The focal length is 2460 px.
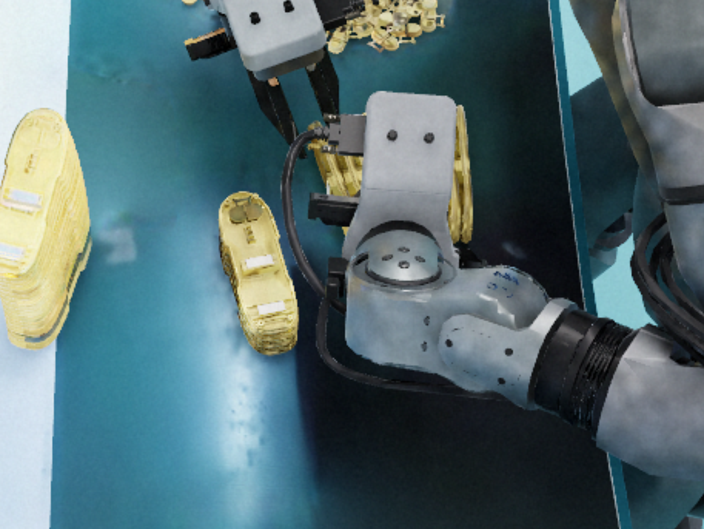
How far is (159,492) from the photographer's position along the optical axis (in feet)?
4.481

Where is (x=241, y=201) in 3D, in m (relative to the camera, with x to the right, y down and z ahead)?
(-0.065, -0.037, 1.450)

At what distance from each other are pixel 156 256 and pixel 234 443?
0.464 ft

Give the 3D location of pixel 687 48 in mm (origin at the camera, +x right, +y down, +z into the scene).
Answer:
(158, -102, 1160)

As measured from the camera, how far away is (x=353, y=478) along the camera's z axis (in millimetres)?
1376

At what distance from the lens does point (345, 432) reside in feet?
4.576

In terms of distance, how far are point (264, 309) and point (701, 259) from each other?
31.9 centimetres

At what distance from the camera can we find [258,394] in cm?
140.9

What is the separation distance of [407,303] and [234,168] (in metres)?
0.282

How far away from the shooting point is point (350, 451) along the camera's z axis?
4.552ft

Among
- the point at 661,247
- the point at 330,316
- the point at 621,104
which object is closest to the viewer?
the point at 661,247

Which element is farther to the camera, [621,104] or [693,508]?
[693,508]

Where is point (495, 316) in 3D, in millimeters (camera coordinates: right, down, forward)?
(72, 26, 1242)

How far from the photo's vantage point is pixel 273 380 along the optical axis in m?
1.415

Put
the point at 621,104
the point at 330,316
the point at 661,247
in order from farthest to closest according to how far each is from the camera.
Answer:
1. the point at 330,316
2. the point at 621,104
3. the point at 661,247

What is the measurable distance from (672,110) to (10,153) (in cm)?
39.1

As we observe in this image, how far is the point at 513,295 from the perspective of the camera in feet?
4.112

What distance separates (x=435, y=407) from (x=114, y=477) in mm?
187

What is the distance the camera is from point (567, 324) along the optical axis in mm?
1238

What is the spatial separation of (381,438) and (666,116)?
312mm

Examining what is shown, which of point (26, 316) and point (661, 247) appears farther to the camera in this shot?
point (26, 316)

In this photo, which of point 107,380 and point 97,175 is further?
point 97,175

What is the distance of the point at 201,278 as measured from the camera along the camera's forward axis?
4.784 ft
